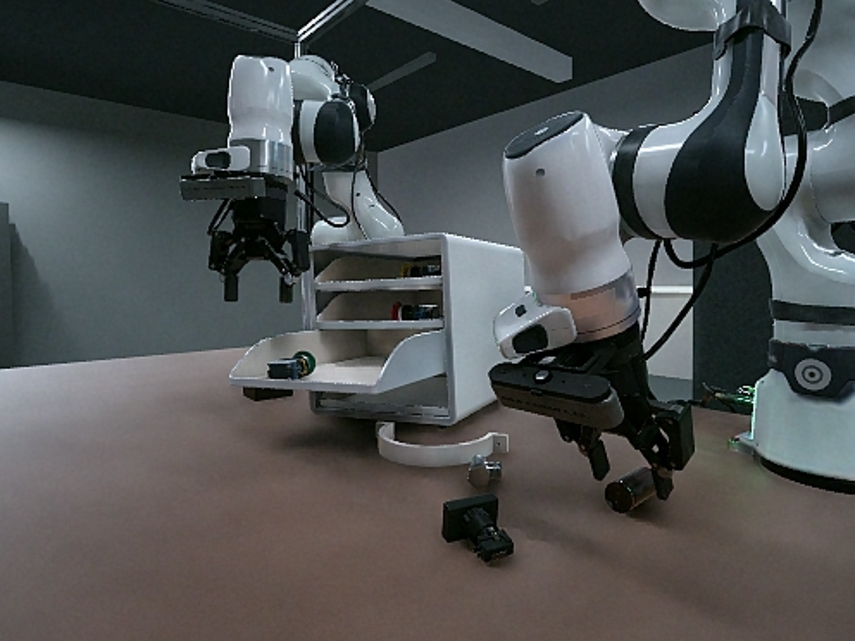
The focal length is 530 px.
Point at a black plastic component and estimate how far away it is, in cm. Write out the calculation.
Location: (490, 538)
Edges: (465, 498), (483, 561)
Size in pixels = √((483 - 465)² + (561 - 498)²) = 66 px
Actual size ≈ 5.6 cm
Depth = focal length · actual size / size in pixels = 530 · 5.6 / 66 = 45.0 cm
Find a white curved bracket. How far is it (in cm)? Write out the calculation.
Location: (393, 448)
Edges: (379, 442), (491, 453)
Size in pixels = √((491 - 379)² + (453 - 442)²) = 113 px
Actual size ≈ 14.6 cm
Depth = focal length · actual size / size in pixels = 530 · 14.6 / 113 = 68.5 cm
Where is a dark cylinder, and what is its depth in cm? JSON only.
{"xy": [624, 498], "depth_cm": 51.2}
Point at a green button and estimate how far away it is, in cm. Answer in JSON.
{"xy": [297, 367], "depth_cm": 75.3}
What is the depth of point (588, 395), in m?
0.390
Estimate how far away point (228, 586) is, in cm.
39.9
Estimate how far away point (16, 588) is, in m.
0.399
